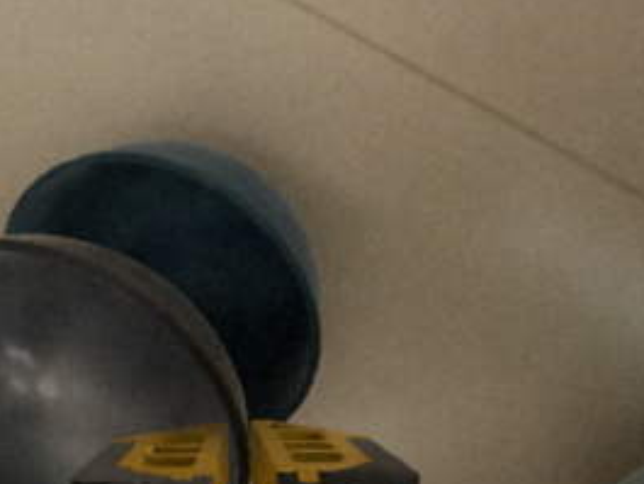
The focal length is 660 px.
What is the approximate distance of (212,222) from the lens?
0.844ft

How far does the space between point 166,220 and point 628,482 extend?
18.8 centimetres

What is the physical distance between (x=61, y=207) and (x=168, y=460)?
143 millimetres

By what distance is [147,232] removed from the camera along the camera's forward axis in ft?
0.87

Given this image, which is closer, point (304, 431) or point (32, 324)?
point (304, 431)

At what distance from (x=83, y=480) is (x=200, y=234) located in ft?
0.51

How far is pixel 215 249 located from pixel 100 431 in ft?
0.27

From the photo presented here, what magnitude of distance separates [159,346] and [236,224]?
6.6 cm

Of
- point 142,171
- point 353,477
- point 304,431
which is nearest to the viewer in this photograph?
point 353,477

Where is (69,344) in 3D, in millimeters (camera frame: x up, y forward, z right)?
(-35, 216, -86)

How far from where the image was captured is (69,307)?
0.21 meters

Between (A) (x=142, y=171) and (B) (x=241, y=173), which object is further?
(A) (x=142, y=171)

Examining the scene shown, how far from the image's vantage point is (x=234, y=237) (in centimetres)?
25.8

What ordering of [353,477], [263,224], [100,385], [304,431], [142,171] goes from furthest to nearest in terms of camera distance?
[142,171] → [100,385] → [263,224] → [304,431] → [353,477]

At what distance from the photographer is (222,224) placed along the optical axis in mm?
257

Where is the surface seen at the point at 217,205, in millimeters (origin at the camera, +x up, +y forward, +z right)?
(14, 253, -41)

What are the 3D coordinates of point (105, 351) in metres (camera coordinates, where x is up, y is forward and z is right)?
(-0.037, 0.214, -0.073)

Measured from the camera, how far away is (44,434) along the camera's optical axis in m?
0.22

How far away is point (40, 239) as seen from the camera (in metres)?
0.16

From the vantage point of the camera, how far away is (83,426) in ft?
0.74

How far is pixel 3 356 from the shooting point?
0.708 feet

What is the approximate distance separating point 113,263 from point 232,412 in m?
0.05
